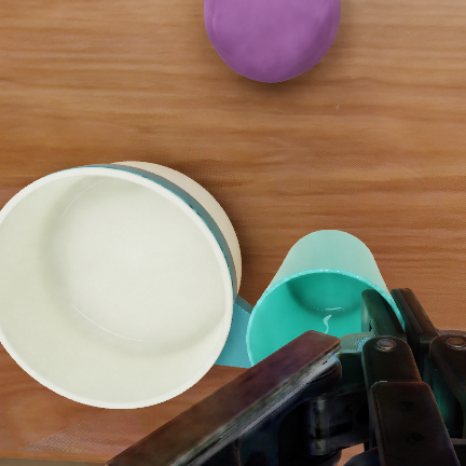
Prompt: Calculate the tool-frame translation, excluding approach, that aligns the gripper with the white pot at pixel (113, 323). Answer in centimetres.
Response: left 14.0, down 6.4

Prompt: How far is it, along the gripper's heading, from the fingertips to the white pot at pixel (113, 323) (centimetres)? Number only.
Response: 12.4

